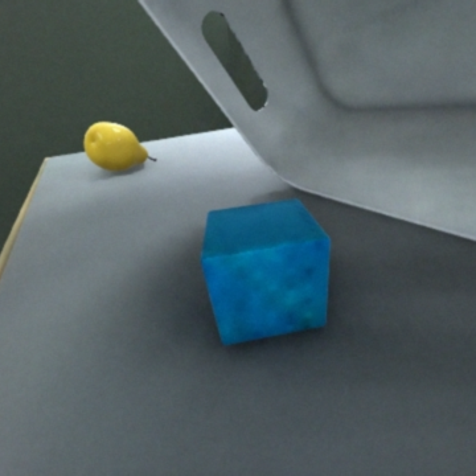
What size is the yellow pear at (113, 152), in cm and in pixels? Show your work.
Real size ≈ 7.0 cm
Endpoints: (100, 166), (133, 133)
Size in the image = √((133 − 100)² + (166 − 133)²) = 47 px
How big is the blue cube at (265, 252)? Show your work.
Real size ≈ 5.2 cm
Endpoints: (258, 203), (277, 334)
Size in the image = √((277 − 258)² + (334 − 203)²) = 132 px
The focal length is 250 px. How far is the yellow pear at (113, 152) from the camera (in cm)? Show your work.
Distance = focal length × real size / size in the image = 250 × 7.0 / 47 = 37.2 cm
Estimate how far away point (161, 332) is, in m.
0.102
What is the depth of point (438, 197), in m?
0.158
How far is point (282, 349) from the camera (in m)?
0.089
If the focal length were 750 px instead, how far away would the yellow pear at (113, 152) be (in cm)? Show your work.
Distance = focal length × real size / size in the image = 750 × 7.0 / 47 = 111.7 cm
